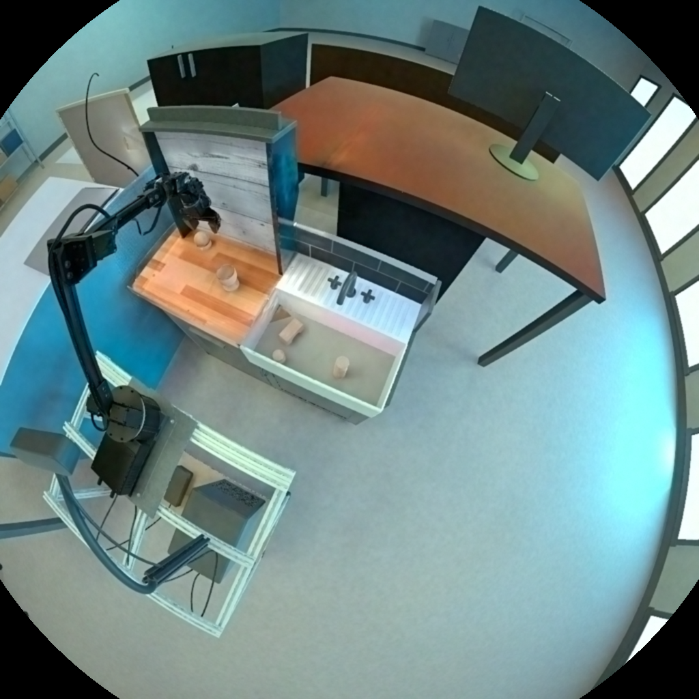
Q1. I want to know how far the surface at [535, 475] is from the camera. Measure in inches.
A1. 43.0

Q2. How far from the camera would you say the surface at [282, 134] is? Measure in inches.
A2. 14.0

Q3. Now find how far the surface at [441, 420] is from the surface at [535, 475]. Measure in inches.
A3. 23.4

